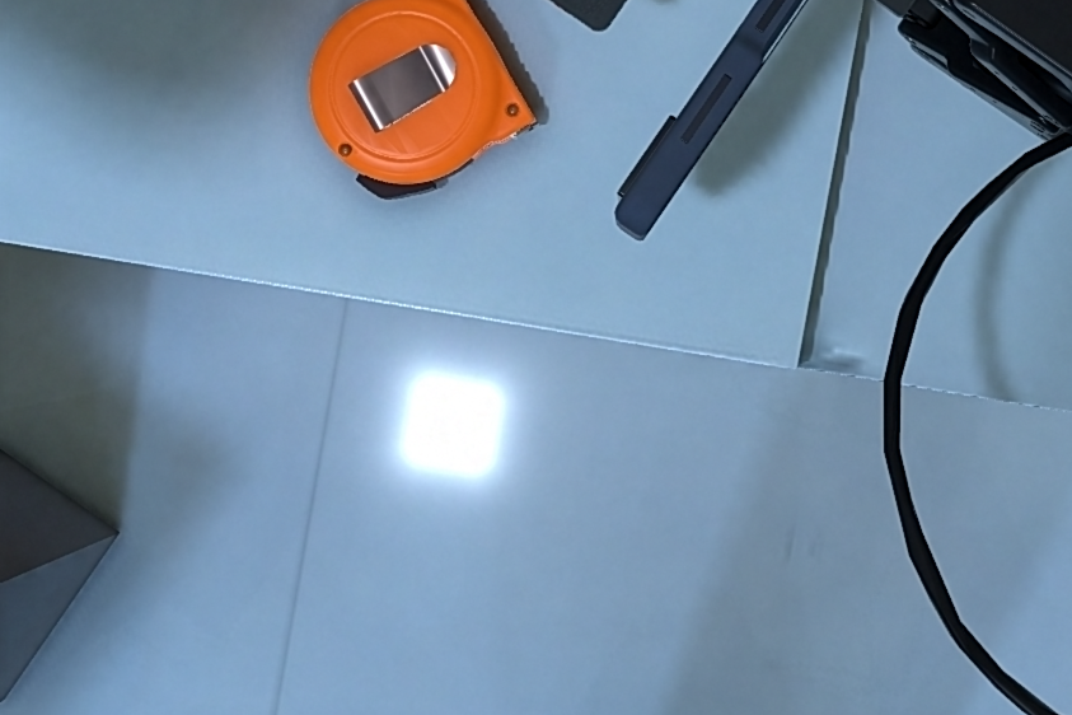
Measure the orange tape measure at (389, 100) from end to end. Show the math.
True size ≈ 6.7 cm
Edges: (325, 141), (490, 39)
Size in the image = √((490 - 325)² + (141 - 39)²) = 194 px
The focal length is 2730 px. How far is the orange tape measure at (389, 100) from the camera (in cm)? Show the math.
Distance from the camera = focal length · true size / size in the image = 2730 · 6.7 / 194 = 94.3 cm
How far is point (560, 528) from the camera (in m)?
1.816
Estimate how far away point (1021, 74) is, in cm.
79.5
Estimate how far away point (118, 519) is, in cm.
181.7
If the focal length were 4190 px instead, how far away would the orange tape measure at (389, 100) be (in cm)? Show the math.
Distance from the camera = focal length · true size / size in the image = 4190 · 6.7 / 194 = 144.7 cm
